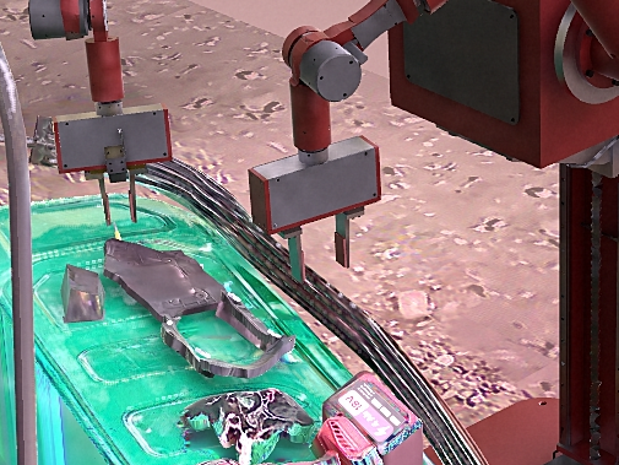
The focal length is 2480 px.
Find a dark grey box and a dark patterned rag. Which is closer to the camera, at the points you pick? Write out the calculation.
Dark grey box: at (80, 297), depth ≈ 335.8 cm
Dark patterned rag: at (261, 416), depth ≈ 304.5 cm
Depths: 304.5 < 335.8
Answer: dark patterned rag
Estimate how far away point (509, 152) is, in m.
3.377
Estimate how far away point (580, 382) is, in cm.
389.0
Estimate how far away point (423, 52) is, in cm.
344.1
